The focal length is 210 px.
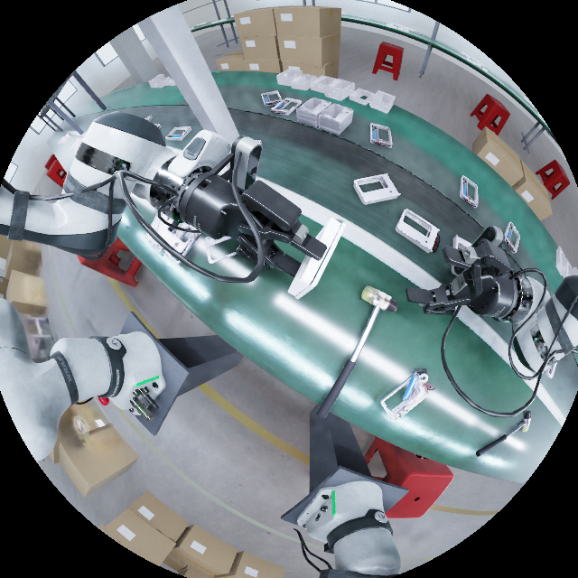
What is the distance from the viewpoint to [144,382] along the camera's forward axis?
0.333 meters

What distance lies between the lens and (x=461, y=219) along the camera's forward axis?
0.412m

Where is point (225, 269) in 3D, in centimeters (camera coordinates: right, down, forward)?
(-13.5, -4.1, 43.3)

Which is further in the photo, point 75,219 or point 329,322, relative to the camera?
point 329,322

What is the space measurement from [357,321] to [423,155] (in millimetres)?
532

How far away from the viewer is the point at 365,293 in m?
0.372

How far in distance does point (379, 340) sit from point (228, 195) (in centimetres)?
36.2

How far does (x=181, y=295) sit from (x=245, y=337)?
176 millimetres

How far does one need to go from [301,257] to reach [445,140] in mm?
690

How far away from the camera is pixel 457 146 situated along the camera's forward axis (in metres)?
0.450

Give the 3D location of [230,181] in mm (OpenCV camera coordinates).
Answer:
(-90, -167, 289)

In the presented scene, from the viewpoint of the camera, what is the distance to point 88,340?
0.816 ft

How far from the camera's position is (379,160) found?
1.507 feet

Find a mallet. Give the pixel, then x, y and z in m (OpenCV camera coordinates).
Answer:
[389, 305], at (0.189, 0.031, 0.365)

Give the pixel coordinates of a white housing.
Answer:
[295, 286]

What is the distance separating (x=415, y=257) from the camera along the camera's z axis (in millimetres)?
407

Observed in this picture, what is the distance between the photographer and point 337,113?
481 millimetres

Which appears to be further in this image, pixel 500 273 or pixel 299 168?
pixel 299 168

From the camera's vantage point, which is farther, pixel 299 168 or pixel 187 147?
pixel 299 168
